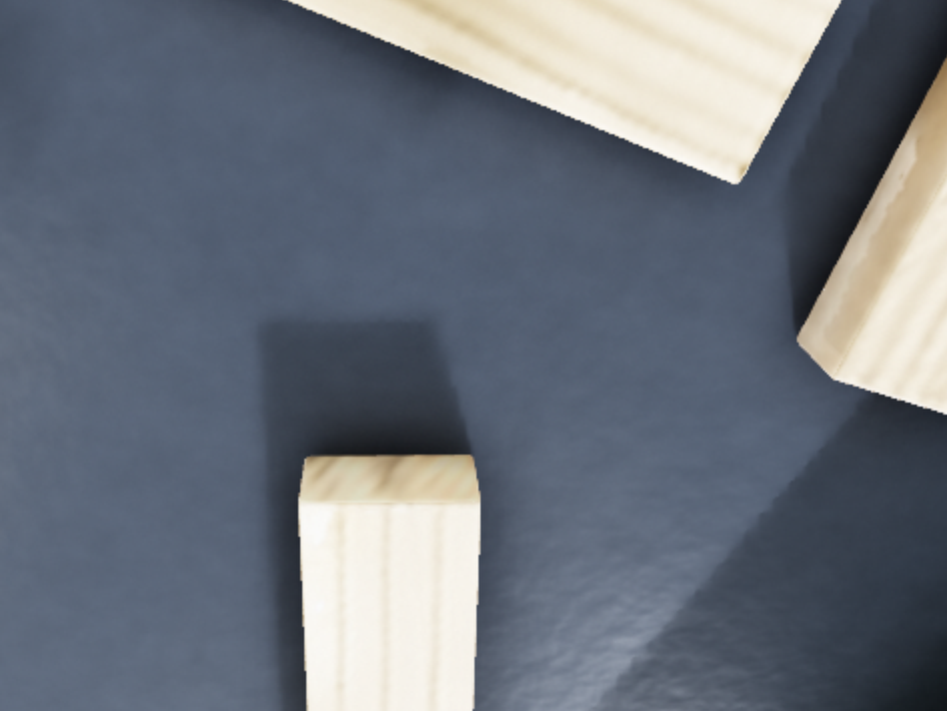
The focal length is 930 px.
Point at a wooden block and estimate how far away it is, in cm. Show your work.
Location: (411, 511)
Endpoints: (306, 666), (474, 666)
Span in the image = 474 - 306 = 168 px
Real span ≈ 2.1 cm
Depth = focal length × real span / span in the image = 930 × 2.1 / 168 = 11.6 cm
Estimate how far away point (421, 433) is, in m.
0.116
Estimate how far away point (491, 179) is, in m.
0.105
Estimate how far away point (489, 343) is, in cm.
11.2
